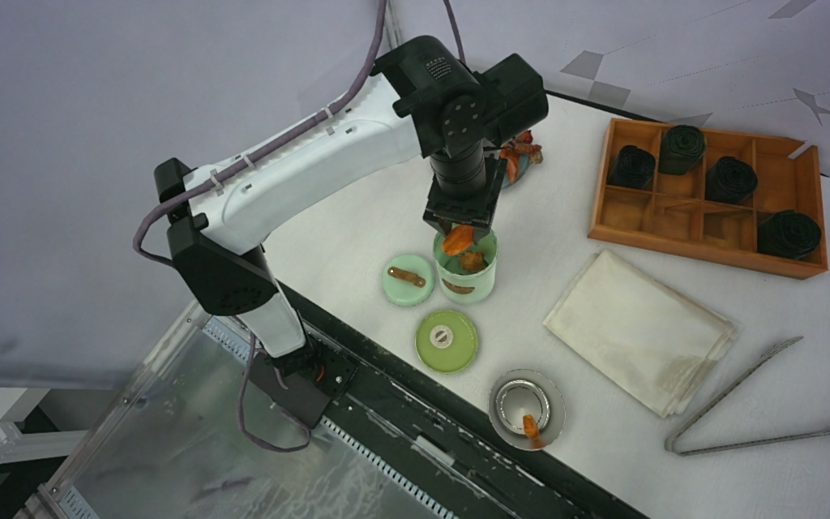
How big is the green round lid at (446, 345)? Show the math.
Actual span: about 11.7 cm
Edge pixels: (446, 309), (446, 374)
Span in the image = 374 - 309 = 65 px
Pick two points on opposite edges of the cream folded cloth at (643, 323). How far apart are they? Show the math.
Actual span: about 19.7 cm
Edge pixels: (606, 375), (670, 287)
Span in the image = sqrt((670 - 606)^2 + (375 - 287)^2) = 109 px
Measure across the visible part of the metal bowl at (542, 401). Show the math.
Actual span: about 11.6 cm
Edge pixels: (500, 436), (553, 383)
Span in the image = sqrt((553 - 500)^2 + (436 - 383)^2) = 75 px
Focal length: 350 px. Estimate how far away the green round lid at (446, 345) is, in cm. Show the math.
Distance from the camera = focal length * actual span / span in the image = 350 * 11.7 / 65 = 63.0 cm
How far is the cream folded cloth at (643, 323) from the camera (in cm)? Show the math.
Distance from the camera = focal length * actual span / span in the image = 350 * 19.7 / 109 = 63.3 cm
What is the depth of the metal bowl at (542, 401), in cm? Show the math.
Distance from the camera = focal length * actual span / span in the image = 350 * 11.6 / 75 = 54.1 cm
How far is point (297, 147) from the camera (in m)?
0.263
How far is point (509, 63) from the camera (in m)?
0.320
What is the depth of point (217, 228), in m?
0.260
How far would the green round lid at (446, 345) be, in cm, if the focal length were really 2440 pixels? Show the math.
Distance from the camera = focal length * actual span / span in the image = 2440 * 11.7 / 65 = 439.2 cm
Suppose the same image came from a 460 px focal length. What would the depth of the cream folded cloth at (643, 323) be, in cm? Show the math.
Distance from the camera = focal length * actual span / span in the image = 460 * 19.7 / 109 = 83.1 cm
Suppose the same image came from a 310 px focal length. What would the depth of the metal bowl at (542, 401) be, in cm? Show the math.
Distance from the camera = focal length * actual span / span in the image = 310 * 11.6 / 75 = 47.9 cm
